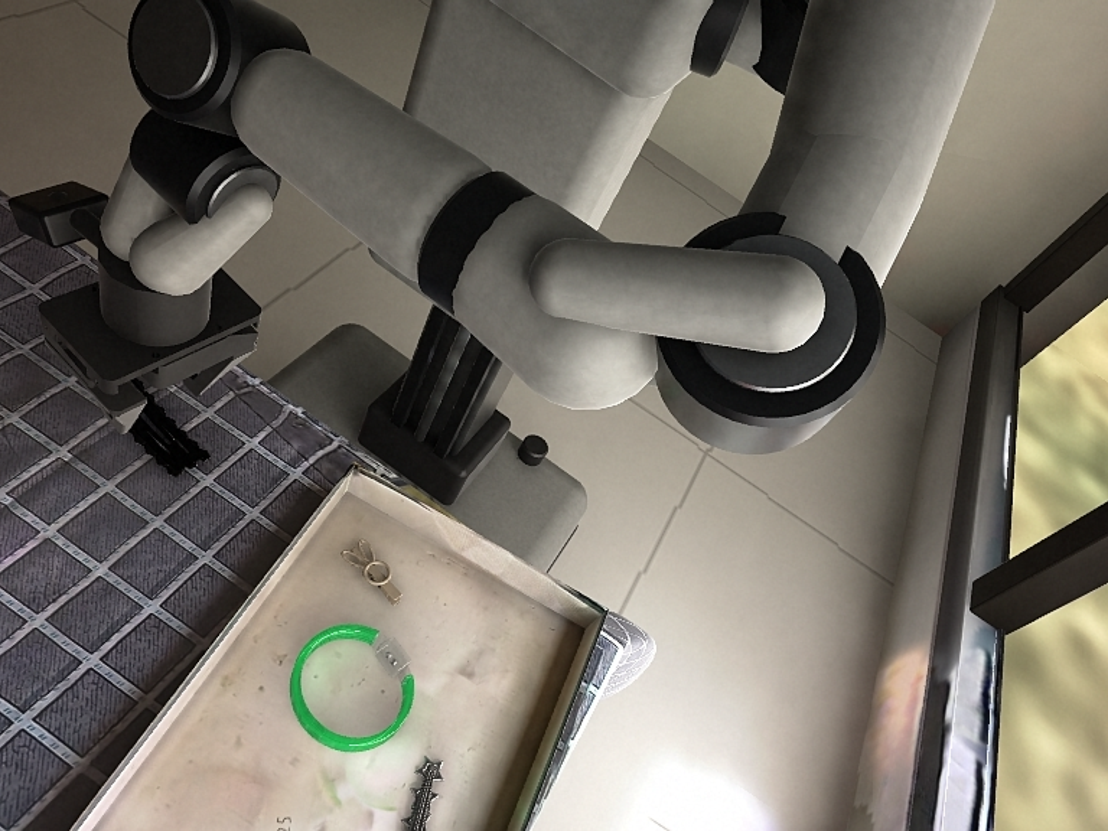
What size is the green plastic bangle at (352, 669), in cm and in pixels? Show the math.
Physical size ≈ 7.7 cm
Edges: (352, 625), (352, 751)
Size in pixels = 751 - 625 = 126 px
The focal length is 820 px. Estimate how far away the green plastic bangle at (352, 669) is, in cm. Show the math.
Depth = focal length × physical size / size in pixels = 820 × 7.7 / 126 = 50.1 cm
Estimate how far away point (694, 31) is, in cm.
47.8
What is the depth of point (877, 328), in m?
0.31
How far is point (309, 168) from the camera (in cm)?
35.5
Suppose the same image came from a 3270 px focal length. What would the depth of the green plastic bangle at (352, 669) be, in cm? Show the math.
Depth = focal length × physical size / size in pixels = 3270 × 7.7 / 126 = 199.8 cm
